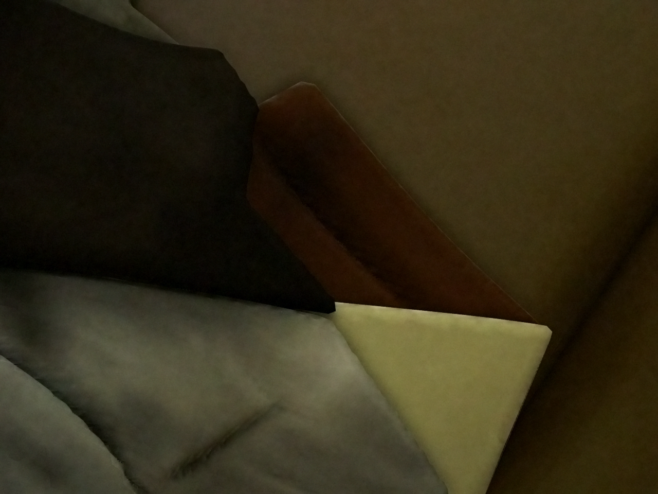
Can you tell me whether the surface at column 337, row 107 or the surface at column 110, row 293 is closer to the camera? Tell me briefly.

That's the surface at column 110, row 293.

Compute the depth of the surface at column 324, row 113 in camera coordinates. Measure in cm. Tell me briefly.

It's 50.4 centimeters away.

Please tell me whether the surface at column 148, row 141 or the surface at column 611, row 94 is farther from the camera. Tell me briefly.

The surface at column 611, row 94 is the more distant one.

